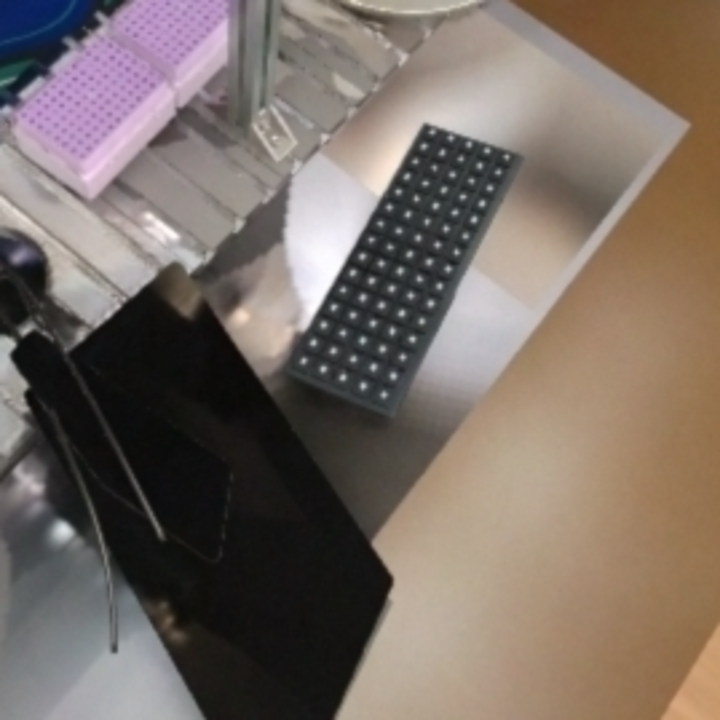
**From where this photo was taken, how far away is the black panel located at (194,512) in inches? Reply in plain English.**
Estimated at 31.1 in.

**Need depth of point (226,362) from the camera. Report lengths in inches. Reply in plain English.**
The camera is 33.8 in from point (226,362).

**Compute the depth of the keyboard located at (408,226) in camera coordinates. Report lengths in inches. Reply in plain English.**
Its depth is about 36.9 in.

**Guess how far the purple pipette tip box located at (191,20) is from the lens. Report lengths in inches. Reply in plain English.**
I'd estimate 36.0 in.

**between point (36,392) and point (563,143) which is further from camera
Reply in plain English.**
Point (563,143) is further away.

**Quick check: how far is the black panel located at (194,512) from the keyboard located at (408,226) in inches? Reply in plain English.**
12.6 in or so.

**Compute the depth of point (293,646) in camera coordinates. Report lengths in inches. Reply in plain English.**
Roughly 30.9 in.

